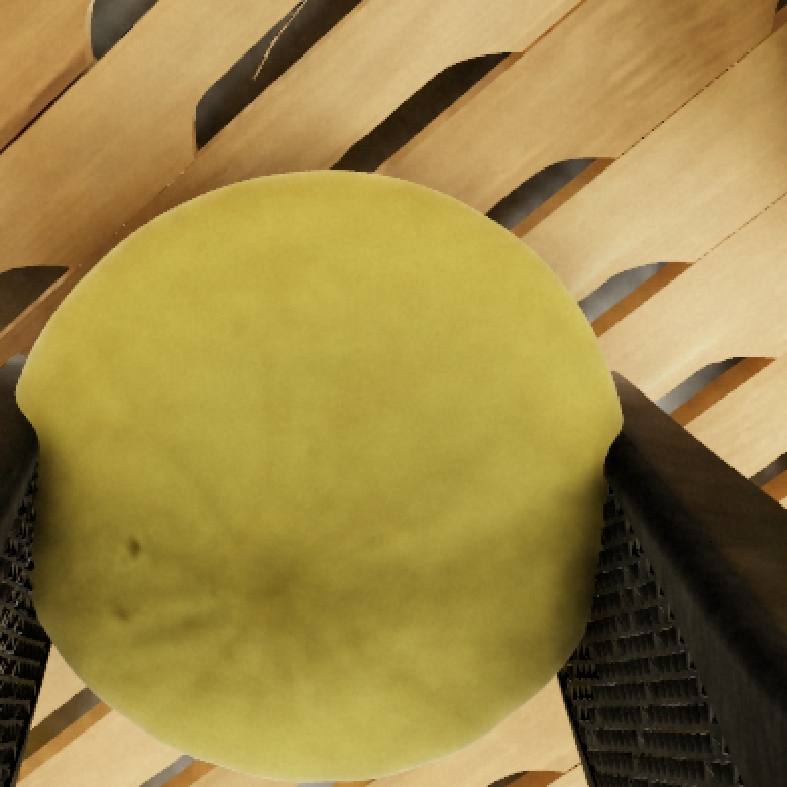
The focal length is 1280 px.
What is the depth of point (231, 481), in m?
0.09
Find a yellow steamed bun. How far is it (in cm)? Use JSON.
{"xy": [235, 566], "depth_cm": 9.4}
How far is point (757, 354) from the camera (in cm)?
13.0
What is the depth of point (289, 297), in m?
0.10
